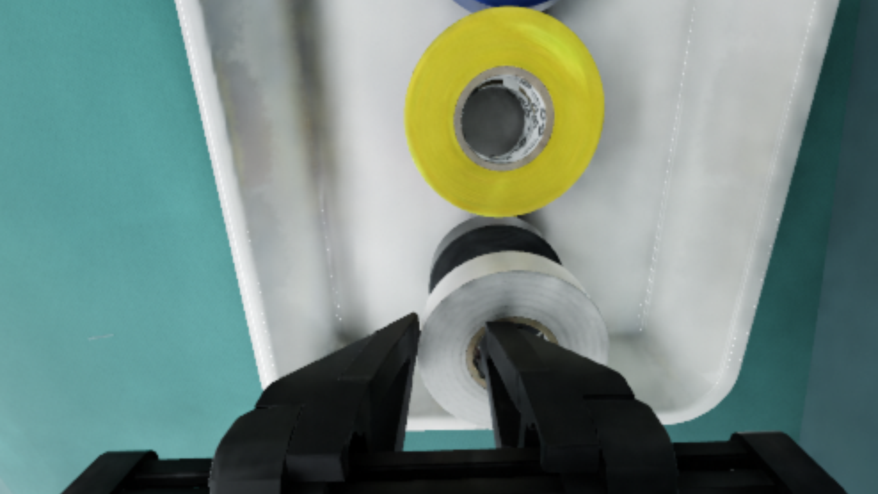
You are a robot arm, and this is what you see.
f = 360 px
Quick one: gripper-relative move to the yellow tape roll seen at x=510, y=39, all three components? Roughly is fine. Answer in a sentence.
The end effector reaches the yellow tape roll seen at x=510, y=39 with its fingertips after moving 2 cm right, 12 cm up and 1 cm forward.
